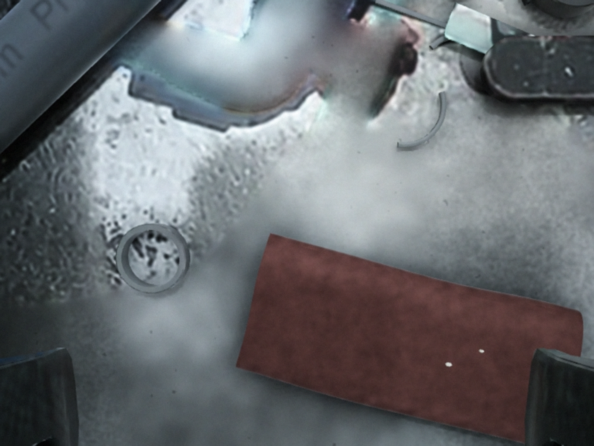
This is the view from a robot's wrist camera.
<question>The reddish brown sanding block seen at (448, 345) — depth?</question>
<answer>Around 0.178 m.</answer>
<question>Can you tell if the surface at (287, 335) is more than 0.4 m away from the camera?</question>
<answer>No.</answer>
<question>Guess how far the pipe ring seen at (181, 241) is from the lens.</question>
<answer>Around 0.194 m.</answer>
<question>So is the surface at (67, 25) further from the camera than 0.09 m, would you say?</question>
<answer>Yes.</answer>
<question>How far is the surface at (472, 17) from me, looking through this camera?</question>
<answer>Around 0.191 m.</answer>
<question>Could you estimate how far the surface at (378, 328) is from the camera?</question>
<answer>Around 0.179 m.</answer>
